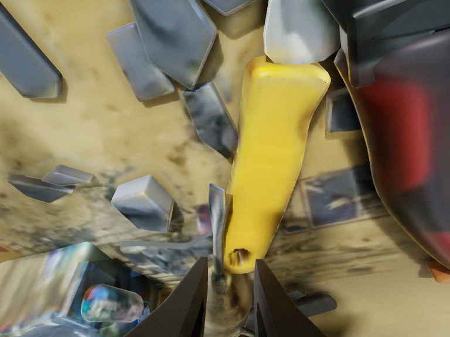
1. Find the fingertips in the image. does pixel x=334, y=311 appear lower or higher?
lower
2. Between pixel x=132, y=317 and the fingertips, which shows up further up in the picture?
the fingertips
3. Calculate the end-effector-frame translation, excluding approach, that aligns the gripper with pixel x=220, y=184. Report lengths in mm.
left: 5 and up: 31
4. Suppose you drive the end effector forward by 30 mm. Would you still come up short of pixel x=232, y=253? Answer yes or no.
no
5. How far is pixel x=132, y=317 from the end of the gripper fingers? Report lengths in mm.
63
